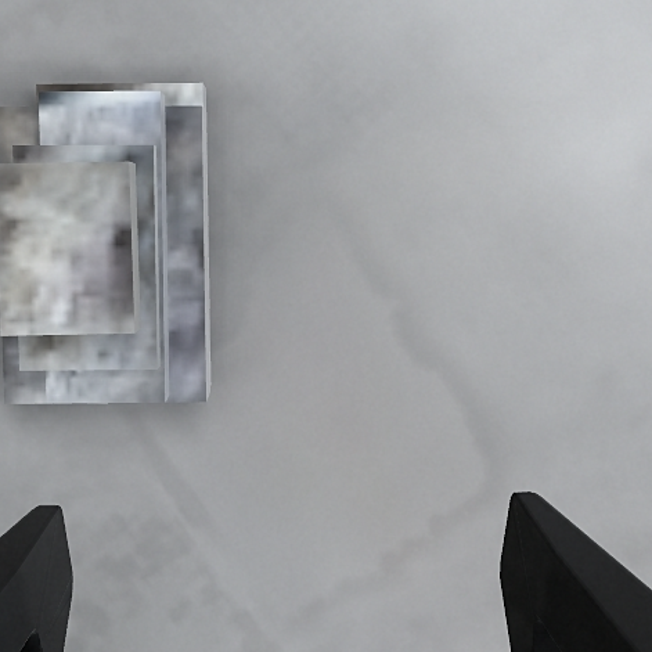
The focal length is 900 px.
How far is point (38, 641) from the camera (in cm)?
10.2
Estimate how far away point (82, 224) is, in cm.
19.9
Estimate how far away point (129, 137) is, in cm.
21.1
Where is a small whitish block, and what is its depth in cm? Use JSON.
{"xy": [90, 281], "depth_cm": 20.0}
